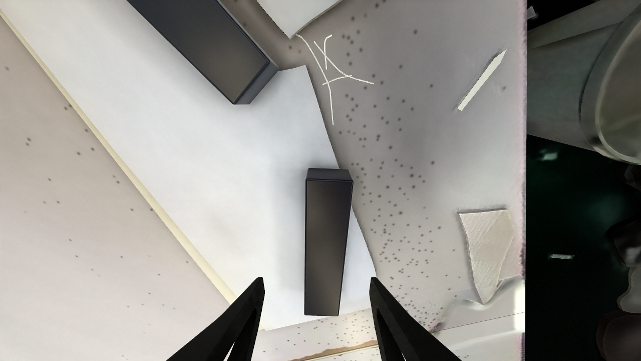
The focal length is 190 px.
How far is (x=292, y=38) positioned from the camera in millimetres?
130

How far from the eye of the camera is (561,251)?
3.830 ft

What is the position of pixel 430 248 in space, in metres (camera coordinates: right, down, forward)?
(0.112, 0.070, 0.195)

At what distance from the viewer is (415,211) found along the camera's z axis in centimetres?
17.9

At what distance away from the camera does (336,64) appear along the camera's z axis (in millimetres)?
135

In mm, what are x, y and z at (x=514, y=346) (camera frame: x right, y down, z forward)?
(257, 221, 254)

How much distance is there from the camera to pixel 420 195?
0.172 meters

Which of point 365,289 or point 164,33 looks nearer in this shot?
point 164,33

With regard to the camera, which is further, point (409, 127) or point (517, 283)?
point (517, 283)

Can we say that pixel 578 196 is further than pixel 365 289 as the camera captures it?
Yes

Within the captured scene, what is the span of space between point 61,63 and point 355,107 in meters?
0.206

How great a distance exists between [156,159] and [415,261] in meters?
0.260

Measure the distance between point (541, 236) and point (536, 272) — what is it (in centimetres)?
29.2

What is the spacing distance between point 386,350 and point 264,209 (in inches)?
5.06

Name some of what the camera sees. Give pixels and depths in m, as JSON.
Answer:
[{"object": "small white scrap", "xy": [489, 251], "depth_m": 0.191}, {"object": "black bar", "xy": [325, 228], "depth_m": 0.149}]

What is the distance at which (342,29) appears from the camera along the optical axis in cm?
12.7

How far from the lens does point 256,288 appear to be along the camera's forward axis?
0.102 metres

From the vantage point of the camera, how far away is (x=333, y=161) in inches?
6.12
